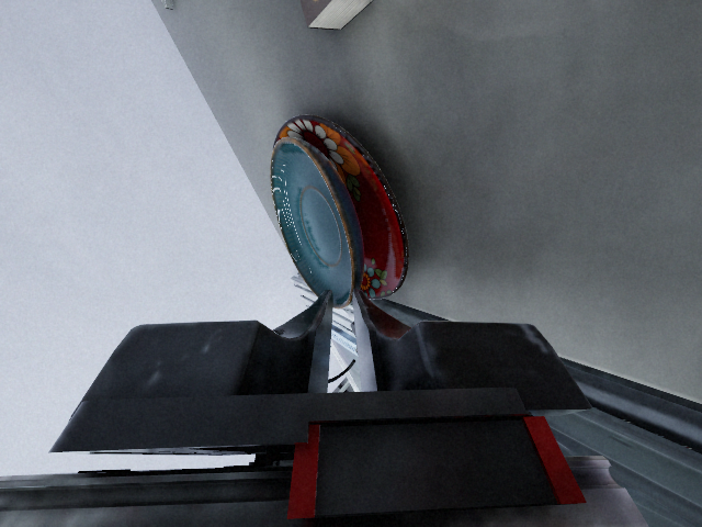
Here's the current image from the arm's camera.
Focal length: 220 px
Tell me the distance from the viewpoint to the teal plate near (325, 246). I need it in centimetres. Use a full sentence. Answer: By my estimate, the teal plate near (325, 246) is 19.2cm from the camera.
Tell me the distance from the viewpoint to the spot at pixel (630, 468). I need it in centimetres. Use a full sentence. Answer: By my estimate, the spot at pixel (630, 468) is 13.2cm from the camera.
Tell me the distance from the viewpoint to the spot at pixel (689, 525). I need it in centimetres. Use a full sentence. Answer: By my estimate, the spot at pixel (689, 525) is 12.3cm from the camera.
